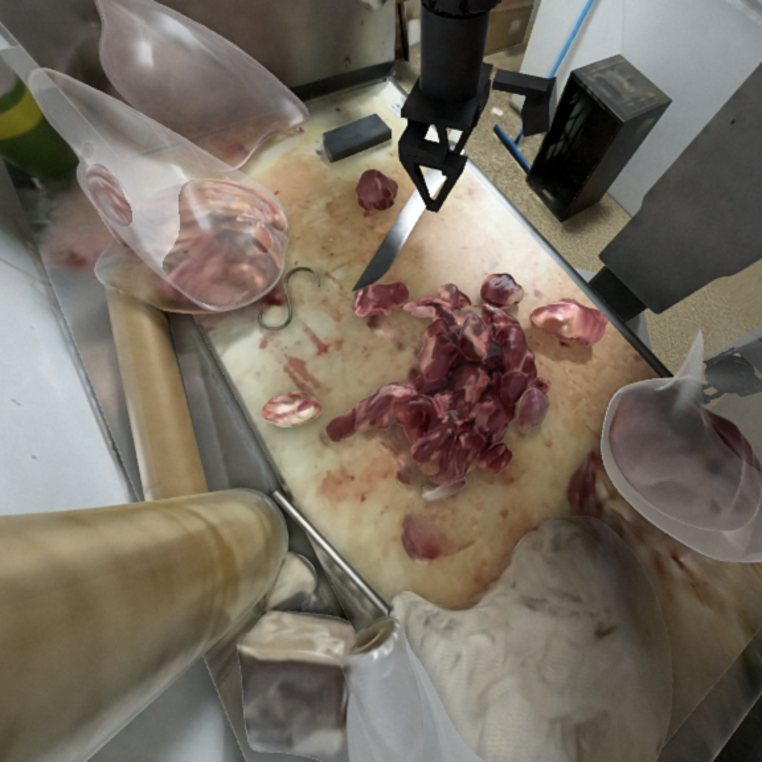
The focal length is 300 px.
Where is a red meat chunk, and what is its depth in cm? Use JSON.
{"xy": [588, 322], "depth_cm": 39.3}
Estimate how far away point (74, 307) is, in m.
0.390
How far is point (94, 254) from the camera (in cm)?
41.7
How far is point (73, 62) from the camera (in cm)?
35.3
